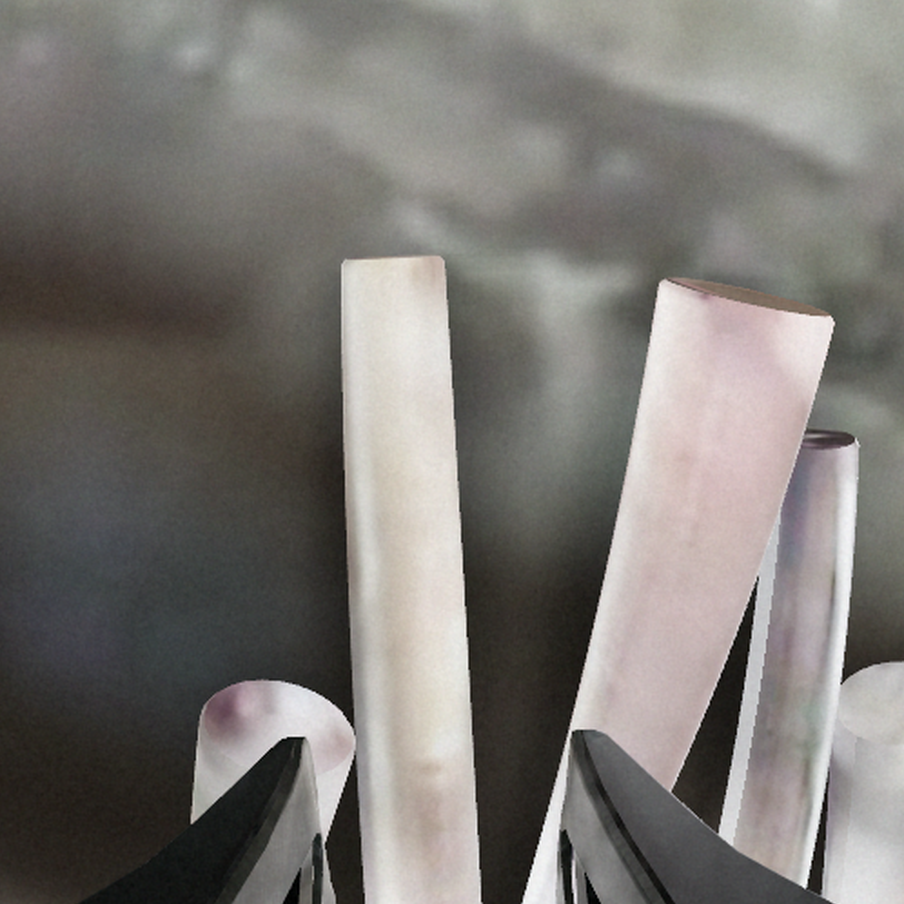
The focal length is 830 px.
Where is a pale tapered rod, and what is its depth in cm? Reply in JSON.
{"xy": [411, 701], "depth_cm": 10.7}
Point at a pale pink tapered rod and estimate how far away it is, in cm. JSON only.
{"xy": [645, 659], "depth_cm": 10.4}
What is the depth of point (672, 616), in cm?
10.2
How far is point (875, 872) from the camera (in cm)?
11.6
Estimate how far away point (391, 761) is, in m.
0.109
